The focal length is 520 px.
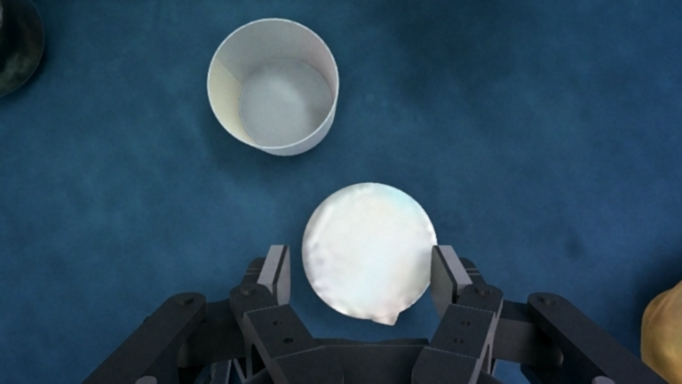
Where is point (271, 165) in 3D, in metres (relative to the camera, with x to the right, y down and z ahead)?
(-0.034, -0.013, 0.257)

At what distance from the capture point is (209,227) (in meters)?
0.256

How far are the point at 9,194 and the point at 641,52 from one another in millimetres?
318

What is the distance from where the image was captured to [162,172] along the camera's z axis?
25.7cm

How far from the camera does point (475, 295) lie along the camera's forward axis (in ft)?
0.525

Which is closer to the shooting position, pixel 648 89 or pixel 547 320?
pixel 547 320

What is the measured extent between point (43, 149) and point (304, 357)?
0.678ft

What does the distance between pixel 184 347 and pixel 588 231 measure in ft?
0.642

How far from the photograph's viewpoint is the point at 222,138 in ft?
0.846

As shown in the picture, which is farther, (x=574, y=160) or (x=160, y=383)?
(x=574, y=160)

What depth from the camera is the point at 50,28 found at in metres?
0.261

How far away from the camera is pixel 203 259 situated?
25.5 cm

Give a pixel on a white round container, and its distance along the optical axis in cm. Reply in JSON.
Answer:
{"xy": [275, 68], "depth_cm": 25.7}

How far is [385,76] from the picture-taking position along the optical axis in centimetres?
25.9

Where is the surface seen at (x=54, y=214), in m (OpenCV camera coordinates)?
(-0.140, 0.011, 0.257)

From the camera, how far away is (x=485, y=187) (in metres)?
0.256

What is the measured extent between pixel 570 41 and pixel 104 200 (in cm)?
24.2

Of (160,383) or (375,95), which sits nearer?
(160,383)
